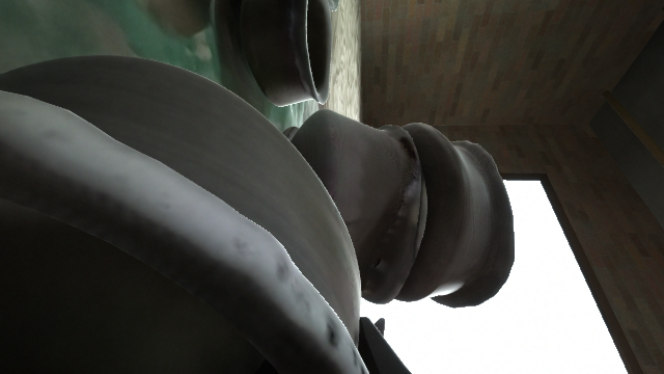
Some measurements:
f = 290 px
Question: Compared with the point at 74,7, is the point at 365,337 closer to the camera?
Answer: Yes

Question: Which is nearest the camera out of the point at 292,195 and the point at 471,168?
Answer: point at 292,195

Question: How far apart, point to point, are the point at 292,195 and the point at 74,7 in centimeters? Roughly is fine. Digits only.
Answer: 21

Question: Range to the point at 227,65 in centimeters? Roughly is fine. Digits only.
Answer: 37

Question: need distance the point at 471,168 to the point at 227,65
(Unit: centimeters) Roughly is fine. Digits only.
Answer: 32

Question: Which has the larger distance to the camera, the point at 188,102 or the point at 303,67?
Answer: point at 303,67

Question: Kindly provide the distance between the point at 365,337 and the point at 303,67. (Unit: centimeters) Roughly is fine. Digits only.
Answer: 36

